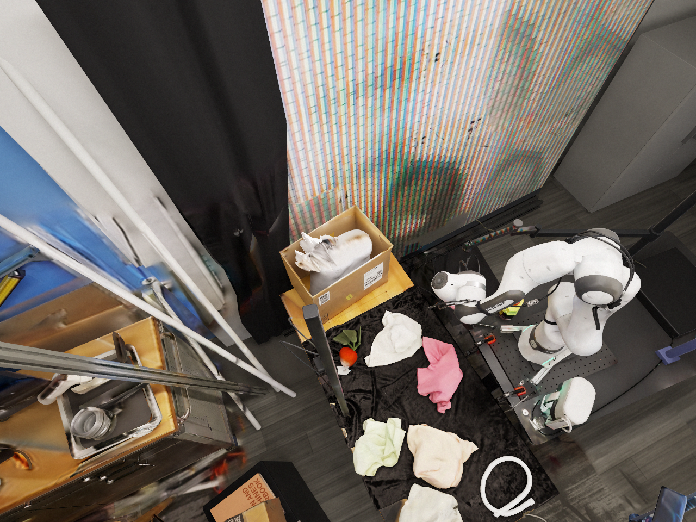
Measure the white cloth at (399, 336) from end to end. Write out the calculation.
Actual size ≈ 23.2 cm
Opposite edges: (387, 364), (408, 317)
Size in pixels = √((408 − 387)² + (364 − 317)²) = 51 px
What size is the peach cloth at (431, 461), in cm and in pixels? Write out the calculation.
Actual size ≈ 18.5 cm
Opposite edges: (423, 479), (446, 431)
Size in pixels = √((446 − 423)² + (479 − 431)²) = 53 px
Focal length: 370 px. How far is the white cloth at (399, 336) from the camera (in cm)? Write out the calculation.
Depth = focal length × actual size / size in pixels = 370 × 23.2 / 51 = 168.3 cm
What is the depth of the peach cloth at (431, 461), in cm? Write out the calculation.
Depth = focal length × actual size / size in pixels = 370 × 18.5 / 53 = 129.2 cm
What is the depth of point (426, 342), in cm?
158.1
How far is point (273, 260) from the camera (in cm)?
179.6
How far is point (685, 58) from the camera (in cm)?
202.5
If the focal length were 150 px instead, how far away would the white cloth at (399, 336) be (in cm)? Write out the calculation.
Depth = focal length × actual size / size in pixels = 150 × 23.2 / 51 = 68.2 cm
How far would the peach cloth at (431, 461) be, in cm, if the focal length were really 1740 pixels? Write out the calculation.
Depth = focal length × actual size / size in pixels = 1740 × 18.5 / 53 = 607.4 cm
